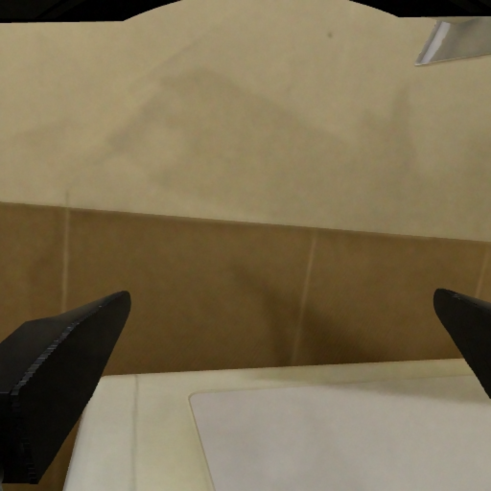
Query: Estimate how far point <363, 488> sits to the left or right of the gripper tips. Use centimetres.
Result: right 6.4 cm
Query: Quick sanity check: is point <331, 309> closer than 83 cm to the end effector tips? (Y/N)
Result: Y
Query: Would the gripper still be short of point <363, 488> after advancing 5 cm in the direction it points? (Y/N)
Result: Y
Query: What lateral correction lines the TCP up with point <228, 26>, in centimetres?
Result: left 4.1 cm
Query: Where along the depth axis is point <228, 26>, counting from the camera, in centimetres?
Result: 43.4 cm
